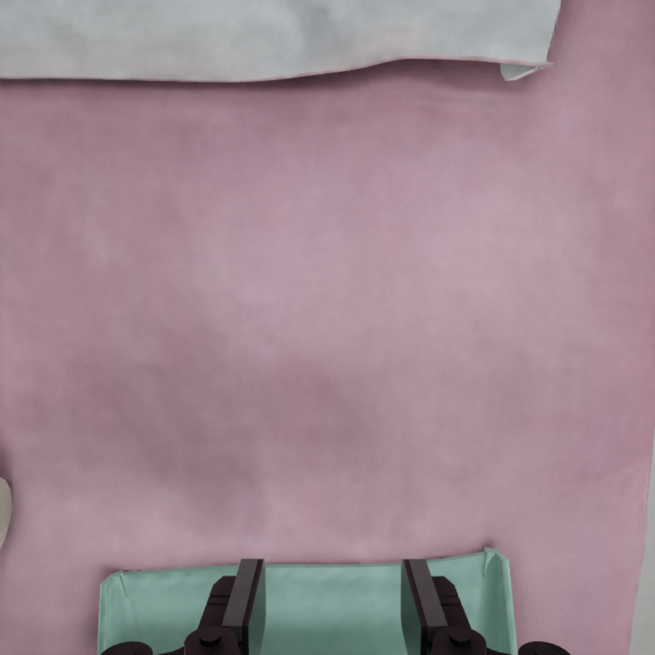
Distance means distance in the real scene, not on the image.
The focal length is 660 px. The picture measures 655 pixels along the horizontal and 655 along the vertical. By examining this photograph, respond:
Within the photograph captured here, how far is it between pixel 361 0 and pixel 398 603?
19.4cm

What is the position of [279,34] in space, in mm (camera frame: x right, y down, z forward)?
(-14, -86, 195)

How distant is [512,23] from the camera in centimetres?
18.9

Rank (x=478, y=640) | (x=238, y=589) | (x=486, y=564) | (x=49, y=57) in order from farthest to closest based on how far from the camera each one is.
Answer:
(x=486, y=564)
(x=49, y=57)
(x=238, y=589)
(x=478, y=640)

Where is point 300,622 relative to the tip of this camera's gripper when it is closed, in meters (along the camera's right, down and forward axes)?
(-0.011, 0.023, 0.036)

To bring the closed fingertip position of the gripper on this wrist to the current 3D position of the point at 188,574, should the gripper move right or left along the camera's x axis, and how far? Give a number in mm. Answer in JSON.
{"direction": "left", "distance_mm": 50}

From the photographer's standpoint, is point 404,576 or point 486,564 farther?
point 486,564

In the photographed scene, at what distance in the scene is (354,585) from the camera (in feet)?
0.750

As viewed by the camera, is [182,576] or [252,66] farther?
[182,576]

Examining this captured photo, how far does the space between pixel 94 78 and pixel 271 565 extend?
0.552 feet

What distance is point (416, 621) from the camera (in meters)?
0.169

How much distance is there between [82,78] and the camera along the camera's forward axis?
0.202 meters

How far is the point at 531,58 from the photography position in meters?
0.192

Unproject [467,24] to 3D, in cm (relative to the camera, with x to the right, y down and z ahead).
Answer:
(4.0, -8.7, 19.0)

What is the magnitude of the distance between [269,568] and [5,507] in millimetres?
91

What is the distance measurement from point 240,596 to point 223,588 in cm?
1.4

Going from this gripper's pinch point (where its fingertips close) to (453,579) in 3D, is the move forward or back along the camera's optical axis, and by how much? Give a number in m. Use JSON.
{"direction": "forward", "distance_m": 0.033}

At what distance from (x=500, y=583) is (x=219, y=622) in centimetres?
10.0

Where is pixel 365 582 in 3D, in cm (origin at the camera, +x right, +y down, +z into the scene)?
(1.3, 8.8, 22.8)

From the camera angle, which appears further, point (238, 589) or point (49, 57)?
point (49, 57)

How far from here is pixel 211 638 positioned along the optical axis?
153mm

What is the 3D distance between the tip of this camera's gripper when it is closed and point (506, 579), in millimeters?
62

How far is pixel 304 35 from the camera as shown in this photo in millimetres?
196

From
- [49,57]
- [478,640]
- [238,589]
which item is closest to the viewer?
[478,640]

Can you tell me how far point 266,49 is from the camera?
19.8cm

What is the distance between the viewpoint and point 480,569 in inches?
8.96
